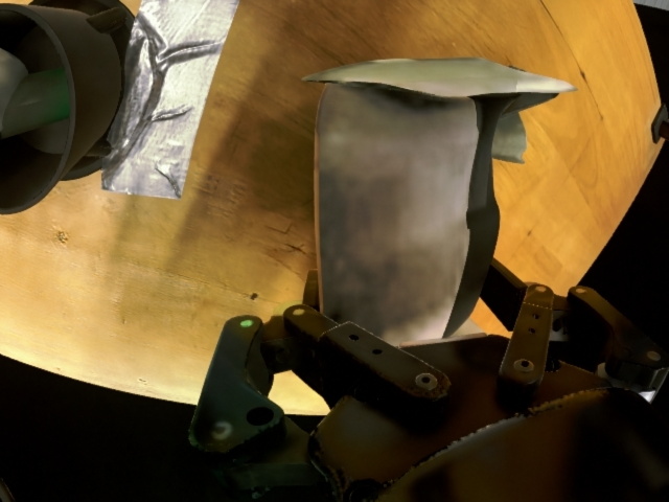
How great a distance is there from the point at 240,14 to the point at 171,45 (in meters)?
0.037

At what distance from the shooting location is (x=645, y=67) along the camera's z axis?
22.5cm

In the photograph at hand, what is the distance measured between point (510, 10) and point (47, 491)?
0.652 metres

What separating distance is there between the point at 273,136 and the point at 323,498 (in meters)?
0.634

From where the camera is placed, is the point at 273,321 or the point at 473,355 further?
the point at 273,321

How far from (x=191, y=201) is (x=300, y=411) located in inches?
10.52

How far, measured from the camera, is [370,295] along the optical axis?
0.359ft

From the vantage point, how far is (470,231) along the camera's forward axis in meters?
0.122

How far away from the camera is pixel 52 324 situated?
0.182 meters

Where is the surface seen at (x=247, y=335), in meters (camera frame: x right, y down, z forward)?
(-0.028, 0.027, 0.101)

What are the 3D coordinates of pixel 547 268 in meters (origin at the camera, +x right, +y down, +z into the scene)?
(0.262, 0.021, 0.349)

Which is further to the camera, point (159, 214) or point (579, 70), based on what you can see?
point (579, 70)

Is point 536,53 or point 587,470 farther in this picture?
point 536,53

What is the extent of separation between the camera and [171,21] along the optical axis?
0.119m

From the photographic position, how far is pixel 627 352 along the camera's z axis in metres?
0.070

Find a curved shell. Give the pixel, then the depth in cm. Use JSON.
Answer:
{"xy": [414, 273], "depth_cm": 11.3}

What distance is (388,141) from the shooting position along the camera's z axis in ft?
0.322

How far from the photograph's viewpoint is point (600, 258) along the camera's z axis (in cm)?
42.9
